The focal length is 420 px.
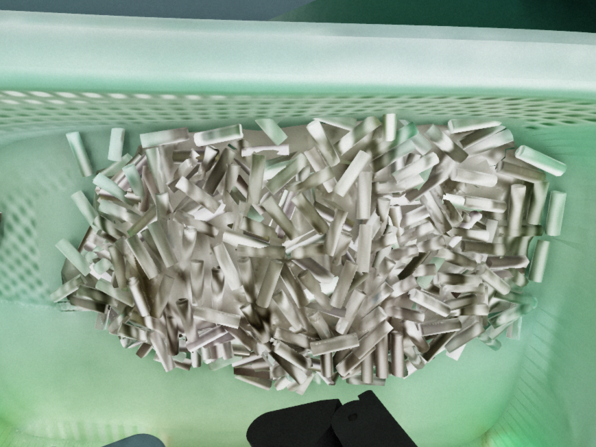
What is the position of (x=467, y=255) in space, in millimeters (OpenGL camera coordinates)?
(66, -13, -176)

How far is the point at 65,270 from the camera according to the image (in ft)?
0.547

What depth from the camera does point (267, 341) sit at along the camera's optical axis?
15.9 centimetres

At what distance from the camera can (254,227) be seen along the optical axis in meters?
0.146

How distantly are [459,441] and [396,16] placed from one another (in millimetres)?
196

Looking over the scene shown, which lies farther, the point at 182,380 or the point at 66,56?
the point at 182,380

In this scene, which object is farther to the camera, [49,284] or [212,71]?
[49,284]

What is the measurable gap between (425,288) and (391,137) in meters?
0.061

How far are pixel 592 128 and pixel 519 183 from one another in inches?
1.42

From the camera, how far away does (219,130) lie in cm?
14.2

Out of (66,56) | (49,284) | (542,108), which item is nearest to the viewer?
(66,56)

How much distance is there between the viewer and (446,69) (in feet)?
0.298

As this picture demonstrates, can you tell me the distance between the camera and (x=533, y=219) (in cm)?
17.6

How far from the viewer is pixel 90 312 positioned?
0.586 ft

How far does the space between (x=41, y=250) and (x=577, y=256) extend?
8.53 inches

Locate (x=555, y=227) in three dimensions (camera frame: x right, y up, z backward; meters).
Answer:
(0.099, -0.002, -0.176)

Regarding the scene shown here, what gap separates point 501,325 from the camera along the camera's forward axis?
190 millimetres

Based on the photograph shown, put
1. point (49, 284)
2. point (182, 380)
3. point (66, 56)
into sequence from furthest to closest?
point (182, 380) > point (49, 284) > point (66, 56)

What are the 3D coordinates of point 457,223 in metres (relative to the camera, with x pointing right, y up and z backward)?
(0.060, 0.000, -0.170)

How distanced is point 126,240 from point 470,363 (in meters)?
0.163

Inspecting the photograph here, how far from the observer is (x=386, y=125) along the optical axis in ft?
0.480

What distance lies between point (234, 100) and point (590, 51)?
0.252 feet

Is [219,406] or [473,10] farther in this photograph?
[219,406]
